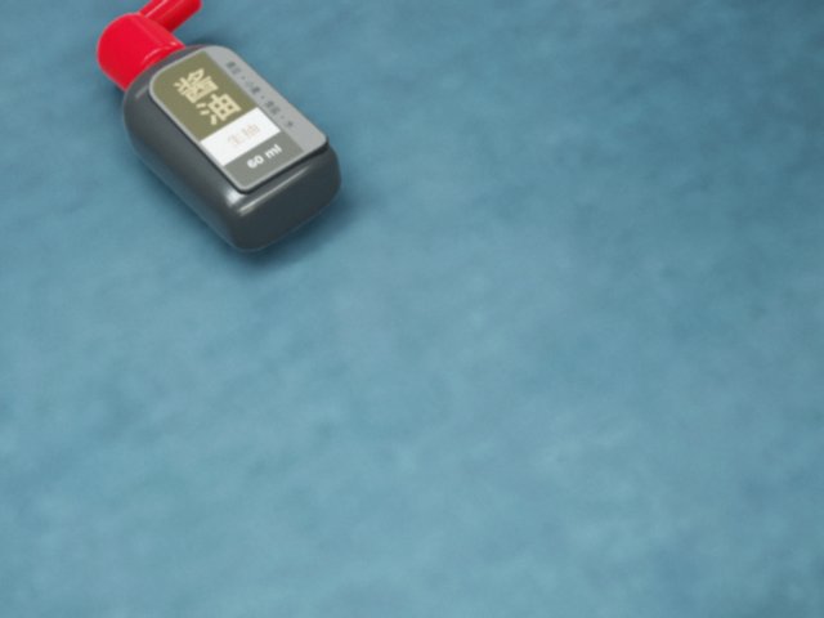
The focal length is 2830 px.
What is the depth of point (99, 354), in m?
0.95
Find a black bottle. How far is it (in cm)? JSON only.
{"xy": [277, 183], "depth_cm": 95.3}
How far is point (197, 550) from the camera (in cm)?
89.9
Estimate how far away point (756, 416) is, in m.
0.90
